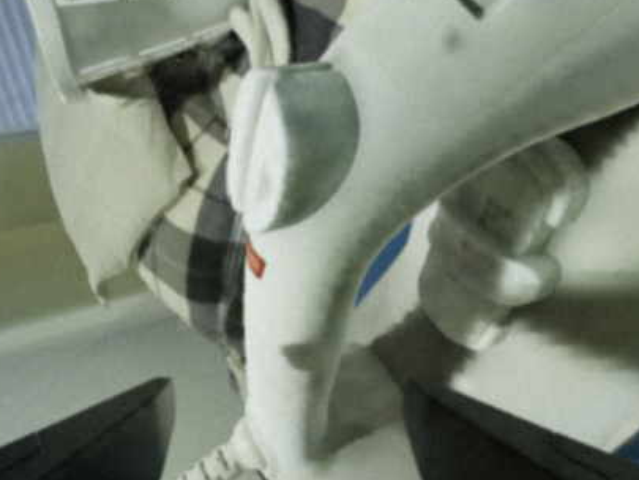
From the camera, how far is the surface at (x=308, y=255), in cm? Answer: 9.5 centimeters
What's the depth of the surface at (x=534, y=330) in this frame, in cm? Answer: 14.6 centimeters
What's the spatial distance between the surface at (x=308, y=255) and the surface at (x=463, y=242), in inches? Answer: 2.4 inches
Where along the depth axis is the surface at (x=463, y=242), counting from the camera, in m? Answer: 0.139 meters
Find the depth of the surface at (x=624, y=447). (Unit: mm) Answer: 155 millimeters
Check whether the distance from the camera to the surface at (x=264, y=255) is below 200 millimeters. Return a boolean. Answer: true
